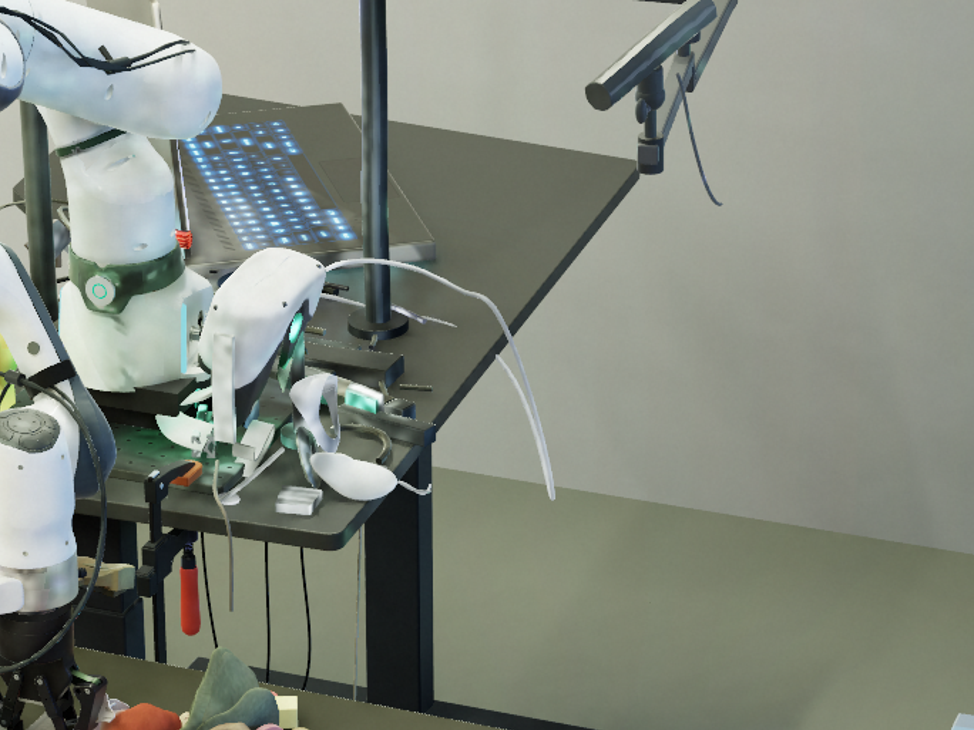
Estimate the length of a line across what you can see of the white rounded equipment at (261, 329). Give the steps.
True span: about 23.2 cm
Endpoints: (202, 451), (299, 253)
Span in the image = sqrt((299 - 202)^2 + (451 - 253)^2) = 220 px
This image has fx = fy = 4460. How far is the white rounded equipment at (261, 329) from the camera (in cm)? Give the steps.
Distance from the camera = focal length * true span / span in the image = 4460 * 23.2 / 220 = 470.3 cm
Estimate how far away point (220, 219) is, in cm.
524.4
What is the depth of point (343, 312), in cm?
505.5
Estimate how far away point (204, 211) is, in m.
5.27
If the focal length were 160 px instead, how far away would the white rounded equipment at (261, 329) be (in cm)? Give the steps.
Distance from the camera = focal length * true span / span in the image = 160 * 23.2 / 220 = 16.9 cm
